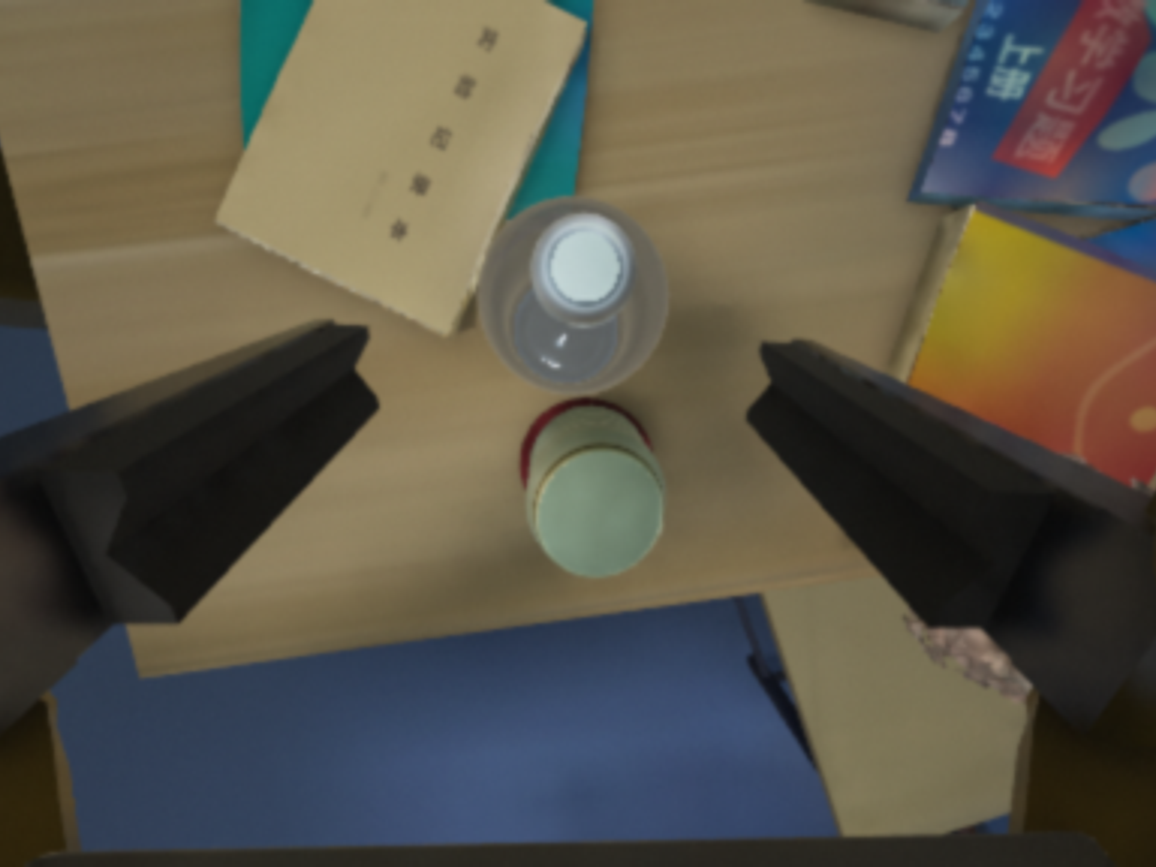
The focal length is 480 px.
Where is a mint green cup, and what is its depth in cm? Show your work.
Pixel: (624, 486)
Edges: (527, 492), (665, 492)
Apparent size = 665 - 527 = 138 px
Real size ~ 6.4 cm
Distance from the camera = focal length * real size / apparent size = 480 * 6.4 / 138 = 22.3 cm
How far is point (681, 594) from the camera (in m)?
0.35
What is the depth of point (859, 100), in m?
0.31
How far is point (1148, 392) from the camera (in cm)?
31.7
